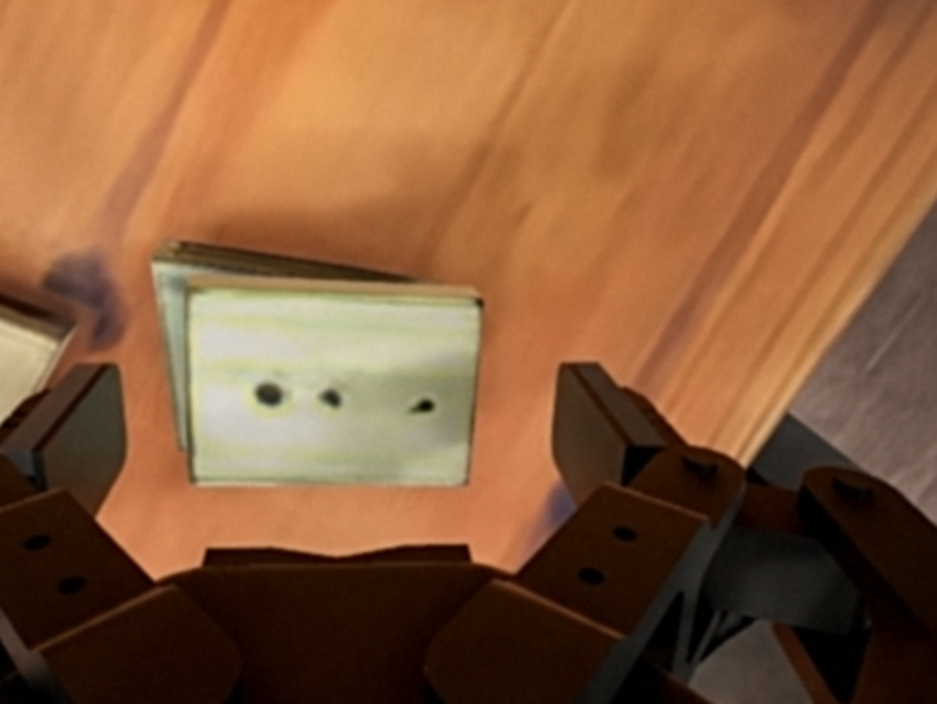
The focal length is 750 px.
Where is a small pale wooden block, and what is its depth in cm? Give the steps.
Pixel: (245, 354)
Opposite edges: (185, 380), (477, 380)
Size in pixels = 477 − 185 = 292 px
Real size ≈ 6.4 cm
Distance = focal length × real size / size in pixels = 750 × 6.4 / 292 = 16.4 cm
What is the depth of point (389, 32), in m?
0.18
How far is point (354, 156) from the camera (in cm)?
18.4
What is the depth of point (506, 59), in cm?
17.9
